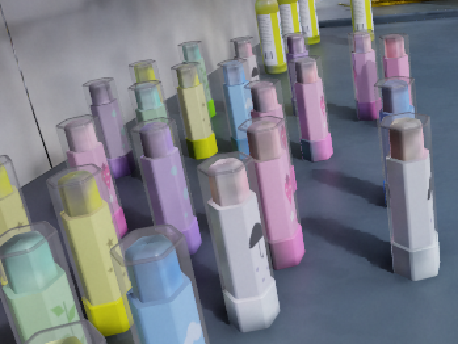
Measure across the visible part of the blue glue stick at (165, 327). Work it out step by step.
Actual span ≈ 2.2 cm
Opposite edges: (132, 335), (204, 319)
Span in pixels = √((204 − 132)² + (335 − 319)²) = 74 px
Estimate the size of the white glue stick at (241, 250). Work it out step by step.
Actual span ≈ 7.8 cm
Opposite edges: (222, 153), (258, 330)
Span in pixels = √((258 − 222)² + (330 − 153)²) = 181 px
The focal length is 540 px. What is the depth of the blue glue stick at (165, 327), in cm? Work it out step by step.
Distance = focal length × actual span ÷ span in pixels = 540 × 2.2 ÷ 74 = 16.1 cm
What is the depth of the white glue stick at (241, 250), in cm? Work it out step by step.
Distance = focal length × actual span ÷ span in pixels = 540 × 7.8 ÷ 181 = 23.3 cm
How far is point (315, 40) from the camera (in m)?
0.810
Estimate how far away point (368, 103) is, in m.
0.455
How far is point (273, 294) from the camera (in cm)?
23.4
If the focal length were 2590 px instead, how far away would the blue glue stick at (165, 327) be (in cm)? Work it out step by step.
Distance = focal length × actual span ÷ span in pixels = 2590 × 2.2 ÷ 74 = 77.0 cm
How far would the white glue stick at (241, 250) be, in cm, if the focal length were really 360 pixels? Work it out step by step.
Distance = focal length × actual span ÷ span in pixels = 360 × 7.8 ÷ 181 = 15.5 cm
